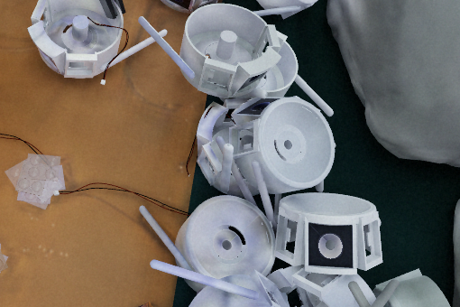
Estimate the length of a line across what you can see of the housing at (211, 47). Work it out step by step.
Actual size ~ 10.6 cm
Edges: (204, 6), (220, 97)
Apparent size = sqrt((220 - 204)**2 + (97 - 6)**2) = 92 px
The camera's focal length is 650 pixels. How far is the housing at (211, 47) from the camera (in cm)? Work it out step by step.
Depth = focal length * actual size / apparent size = 650 * 10.6 / 92 = 74.9 cm
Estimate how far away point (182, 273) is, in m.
0.60
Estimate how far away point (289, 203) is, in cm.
68.3
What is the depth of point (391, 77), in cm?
75.9
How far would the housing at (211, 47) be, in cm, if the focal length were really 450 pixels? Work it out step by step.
Depth = focal length * actual size / apparent size = 450 * 10.6 / 92 = 51.8 cm
